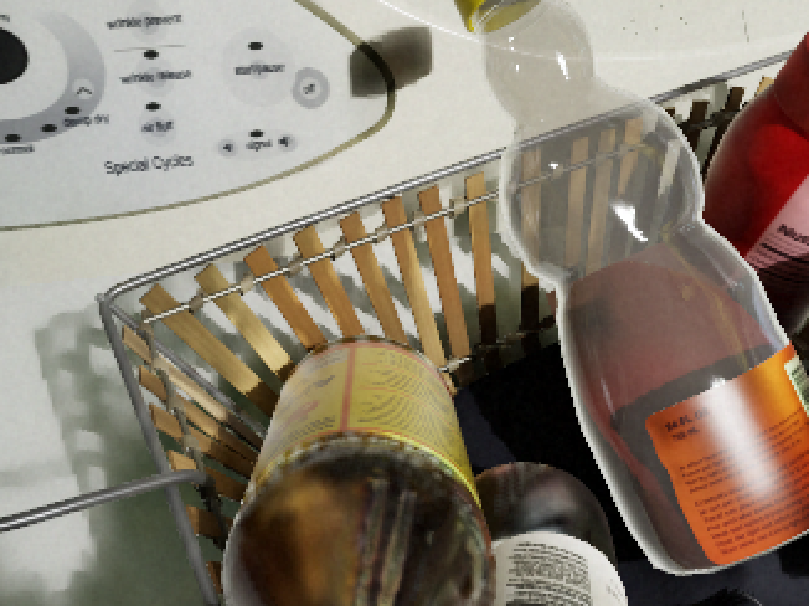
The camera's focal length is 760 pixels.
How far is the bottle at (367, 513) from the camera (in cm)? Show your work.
True size ≈ 6.0 cm
Edges: (241, 507), (486, 519)
Apparent size = √((486 − 241)² + (519 − 507)²) = 245 px
Distance from the camera = focal length × true size ÷ apparent size = 760 × 6.0 ÷ 245 = 18.6 cm
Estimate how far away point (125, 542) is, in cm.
31.4
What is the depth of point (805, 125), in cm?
25.7
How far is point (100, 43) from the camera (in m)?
0.337
